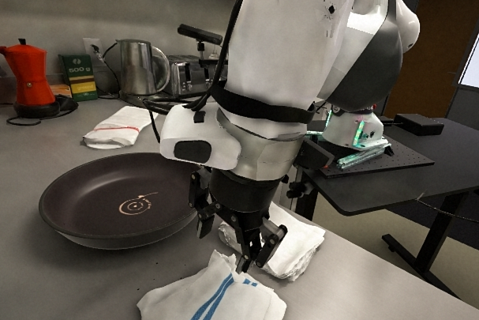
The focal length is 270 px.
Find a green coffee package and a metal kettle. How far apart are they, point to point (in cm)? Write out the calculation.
Green coffee package: pixel (73, 70), depth ≈ 107.8 cm
Metal kettle: pixel (138, 71), depth ≈ 117.2 cm
Gap in the image plane ≈ 21.0 cm
Depth gap = 117.2 − 107.8 = 9.4 cm
Straight-line distance = √(gap in the image plane² + depth gap²) = √(21.0² + 9.4²) = 23.0 cm
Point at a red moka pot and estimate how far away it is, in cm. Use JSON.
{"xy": [35, 80], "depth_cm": 89.9}
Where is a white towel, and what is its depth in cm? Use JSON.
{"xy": [102, 137], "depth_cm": 84.6}
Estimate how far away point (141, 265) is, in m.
0.47
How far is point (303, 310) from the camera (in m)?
0.44
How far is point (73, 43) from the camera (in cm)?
110.3
